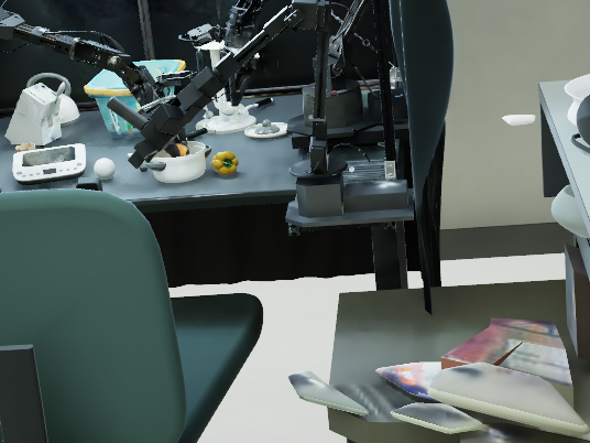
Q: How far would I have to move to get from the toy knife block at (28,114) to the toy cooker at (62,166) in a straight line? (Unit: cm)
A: 31 cm
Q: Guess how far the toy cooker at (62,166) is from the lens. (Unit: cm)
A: 287 cm
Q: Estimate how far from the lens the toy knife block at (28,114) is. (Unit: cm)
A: 313 cm
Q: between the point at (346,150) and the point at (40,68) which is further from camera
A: the point at (40,68)
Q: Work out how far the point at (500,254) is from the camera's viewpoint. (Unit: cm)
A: 429 cm
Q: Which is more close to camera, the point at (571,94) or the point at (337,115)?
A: the point at (571,94)
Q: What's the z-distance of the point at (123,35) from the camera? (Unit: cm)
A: 338 cm
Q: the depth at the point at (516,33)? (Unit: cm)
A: 406 cm
